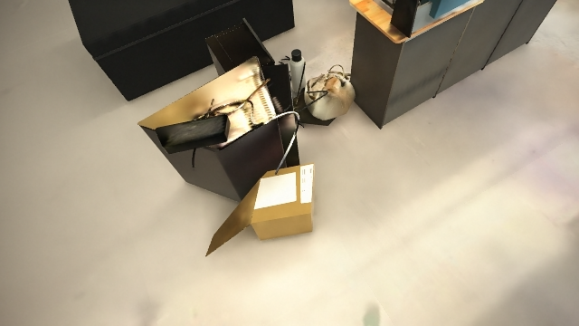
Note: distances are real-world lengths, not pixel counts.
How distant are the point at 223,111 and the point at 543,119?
1.536 meters

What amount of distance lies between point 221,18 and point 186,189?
3.047ft

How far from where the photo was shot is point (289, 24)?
203.8 centimetres

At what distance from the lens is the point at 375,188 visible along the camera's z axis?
4.969ft

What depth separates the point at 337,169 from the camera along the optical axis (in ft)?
5.176

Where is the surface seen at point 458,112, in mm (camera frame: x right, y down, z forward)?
(853, -254, 1679)

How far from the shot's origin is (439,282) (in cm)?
130.2

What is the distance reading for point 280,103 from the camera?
1.224 meters

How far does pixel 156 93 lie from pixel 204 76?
29.5 centimetres

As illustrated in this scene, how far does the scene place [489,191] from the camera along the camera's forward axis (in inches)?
57.65

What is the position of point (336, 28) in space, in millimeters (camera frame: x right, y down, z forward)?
(288, -831, 2055)

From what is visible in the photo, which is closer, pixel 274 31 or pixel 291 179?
pixel 291 179

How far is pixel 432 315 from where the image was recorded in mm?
1247

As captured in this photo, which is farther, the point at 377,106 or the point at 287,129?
the point at 377,106

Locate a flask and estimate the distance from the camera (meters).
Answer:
(295, 67), 1.661 meters

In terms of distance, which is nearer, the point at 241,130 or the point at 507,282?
the point at 241,130

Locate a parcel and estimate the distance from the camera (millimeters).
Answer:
[284, 211], 1251 millimeters

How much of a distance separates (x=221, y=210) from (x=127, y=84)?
0.903 m

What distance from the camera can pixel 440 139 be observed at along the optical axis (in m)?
1.614
